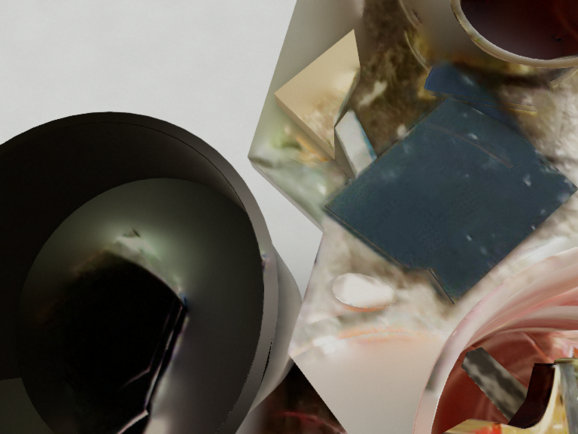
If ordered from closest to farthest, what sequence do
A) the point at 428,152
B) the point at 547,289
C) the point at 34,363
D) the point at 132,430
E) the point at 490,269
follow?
the point at 547,289 < the point at 490,269 < the point at 428,152 < the point at 132,430 < the point at 34,363

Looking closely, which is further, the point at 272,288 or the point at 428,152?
the point at 272,288

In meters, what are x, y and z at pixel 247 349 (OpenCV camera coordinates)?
(-0.065, 0.206, 0.662)

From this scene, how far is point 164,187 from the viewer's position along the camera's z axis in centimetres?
75.4

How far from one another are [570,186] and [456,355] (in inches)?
10.19

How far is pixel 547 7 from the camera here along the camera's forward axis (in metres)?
0.428

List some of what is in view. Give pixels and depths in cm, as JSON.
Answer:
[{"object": "dark blue square", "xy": [466, 178], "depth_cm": 39.8}, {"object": "small white strip", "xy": [358, 160], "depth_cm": 41.1}, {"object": "wooden block", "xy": [310, 101], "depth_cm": 42.3}, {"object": "mottled grey scraper", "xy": [491, 377], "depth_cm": 34.9}]

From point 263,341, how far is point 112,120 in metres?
0.353

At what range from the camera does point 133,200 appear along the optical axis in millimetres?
755

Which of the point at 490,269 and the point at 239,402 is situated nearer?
the point at 490,269

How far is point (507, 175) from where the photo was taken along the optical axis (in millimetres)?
394

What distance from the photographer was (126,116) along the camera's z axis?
0.568m

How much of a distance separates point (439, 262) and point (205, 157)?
1.016 ft

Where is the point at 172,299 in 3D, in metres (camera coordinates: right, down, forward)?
(-0.191, 0.135, 0.698)

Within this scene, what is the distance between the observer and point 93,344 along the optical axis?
693mm

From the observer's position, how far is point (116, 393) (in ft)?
2.190

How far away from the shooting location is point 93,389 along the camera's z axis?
67.3 cm

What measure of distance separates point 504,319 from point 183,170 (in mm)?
538
